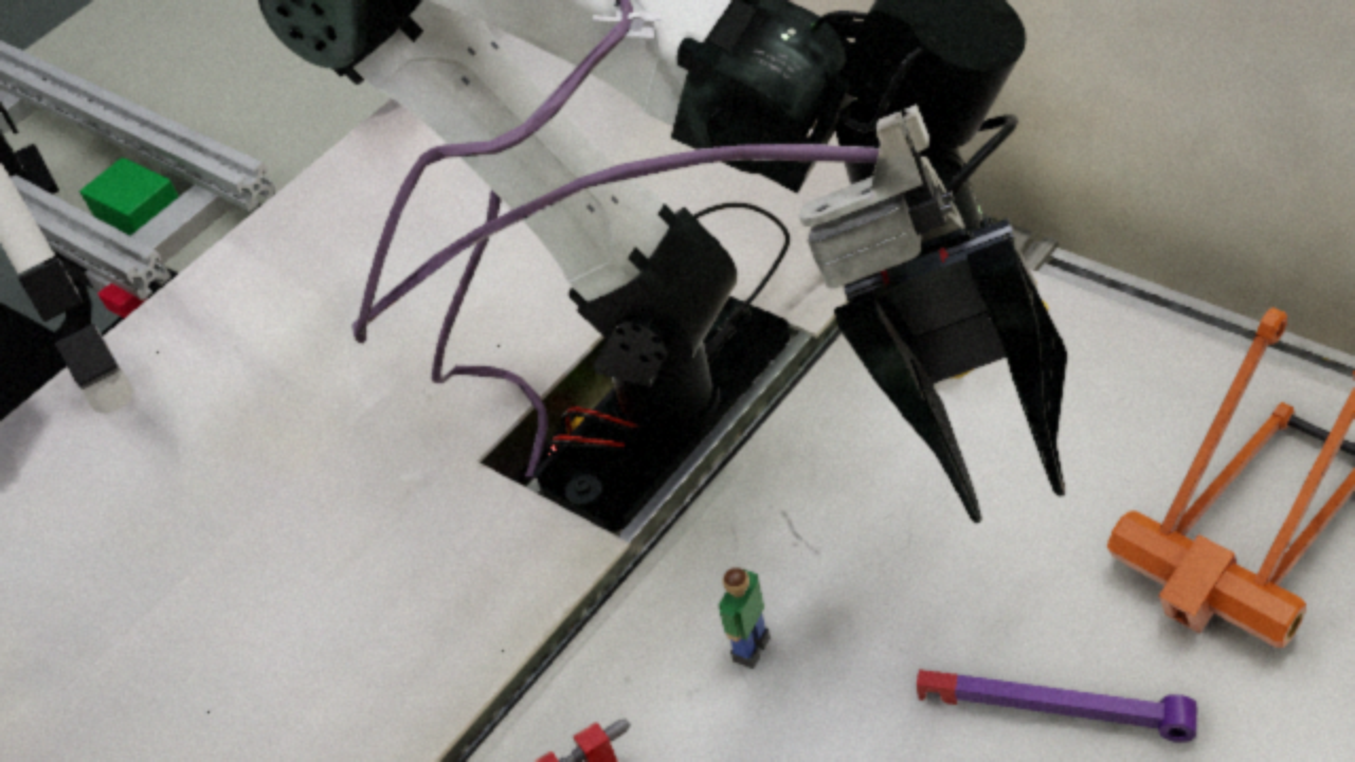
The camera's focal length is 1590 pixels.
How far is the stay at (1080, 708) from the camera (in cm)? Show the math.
Physical size ≈ 14.9 cm
Edge pixels: (917, 693), (1198, 720)
Size in pixels = sqrt((1198 - 917)^2 + (720 - 693)^2) = 282 px
Depth = focal length * physical size / size in pixels = 1590 * 14.9 / 282 = 84.0 cm
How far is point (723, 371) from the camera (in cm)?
106.5
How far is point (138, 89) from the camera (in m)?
1.446
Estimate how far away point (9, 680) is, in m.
0.992
